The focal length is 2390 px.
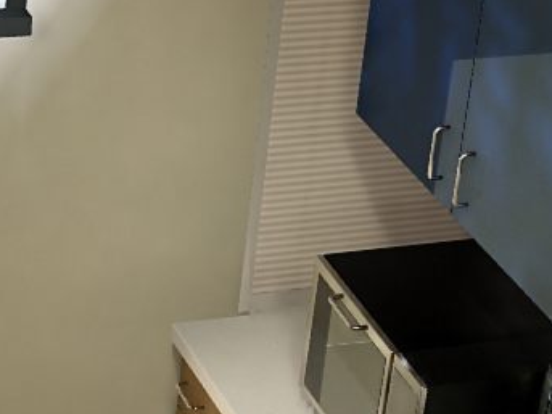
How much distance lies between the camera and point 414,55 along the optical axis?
4.438 metres

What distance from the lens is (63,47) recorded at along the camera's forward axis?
4.638 meters

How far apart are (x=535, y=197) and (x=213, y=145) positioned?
100.3cm

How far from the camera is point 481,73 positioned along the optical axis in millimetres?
4192

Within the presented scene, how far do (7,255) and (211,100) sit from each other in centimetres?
51.5

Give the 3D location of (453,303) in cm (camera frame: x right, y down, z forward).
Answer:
(33.7, 18.4, 455.3)

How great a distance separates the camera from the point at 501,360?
4.381 m

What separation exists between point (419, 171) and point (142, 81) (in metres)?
0.628

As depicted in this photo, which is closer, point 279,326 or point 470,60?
point 470,60

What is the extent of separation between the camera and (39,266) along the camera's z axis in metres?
4.848

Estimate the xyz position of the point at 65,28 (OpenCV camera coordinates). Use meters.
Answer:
(-0.408, -0.345, 4.619)

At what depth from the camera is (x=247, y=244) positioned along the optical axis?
5014 mm

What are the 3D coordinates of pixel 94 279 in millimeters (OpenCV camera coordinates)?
(-373, 149, 4912)

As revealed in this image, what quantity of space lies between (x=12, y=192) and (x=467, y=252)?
0.912 metres

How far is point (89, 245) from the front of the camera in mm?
4870

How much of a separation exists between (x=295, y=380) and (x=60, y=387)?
0.506 meters

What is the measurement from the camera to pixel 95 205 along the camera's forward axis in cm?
483.1

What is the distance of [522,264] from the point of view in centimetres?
411.6

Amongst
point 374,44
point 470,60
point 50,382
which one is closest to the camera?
point 470,60

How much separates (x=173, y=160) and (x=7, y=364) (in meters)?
0.548

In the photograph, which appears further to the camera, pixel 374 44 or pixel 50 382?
pixel 50 382

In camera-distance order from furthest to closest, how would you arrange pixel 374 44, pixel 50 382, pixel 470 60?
1. pixel 50 382
2. pixel 374 44
3. pixel 470 60

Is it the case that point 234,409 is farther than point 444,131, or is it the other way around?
point 234,409
